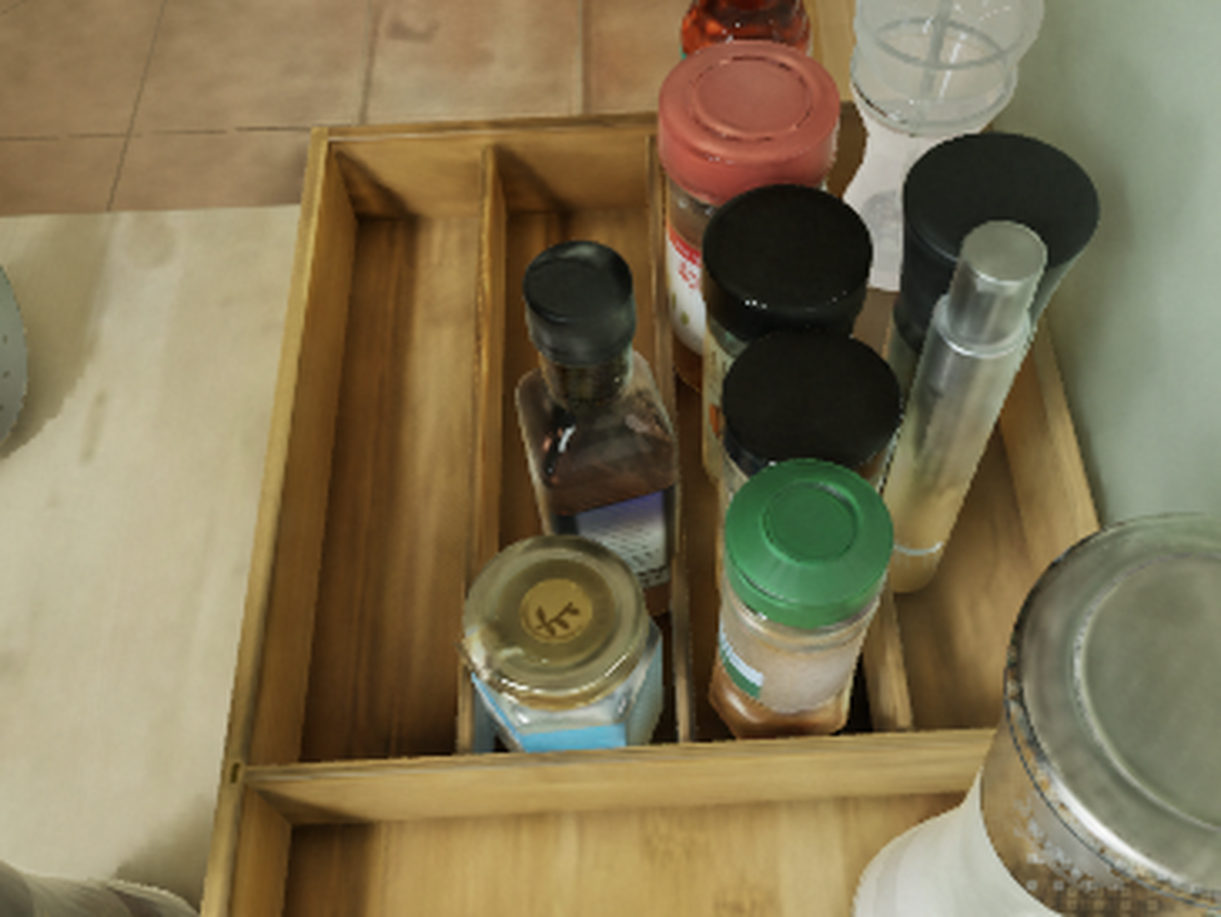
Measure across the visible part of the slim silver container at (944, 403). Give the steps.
Physical size: about 2.4 cm
Edges: (909, 389), (993, 422)
Apparent size = sqrt((993 - 909)^2 + (422 - 389)^2) = 90 px
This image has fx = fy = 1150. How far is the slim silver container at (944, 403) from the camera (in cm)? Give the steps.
Distance from the camera = focal length * physical size / apparent size = 1150 * 2.4 / 90 = 30.7 cm
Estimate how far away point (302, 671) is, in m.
0.380
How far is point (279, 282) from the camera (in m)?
0.480
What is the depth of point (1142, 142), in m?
0.335
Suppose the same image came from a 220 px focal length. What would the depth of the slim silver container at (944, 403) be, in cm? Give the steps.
Distance from the camera = focal length * physical size / apparent size = 220 * 2.4 / 90 = 5.9 cm
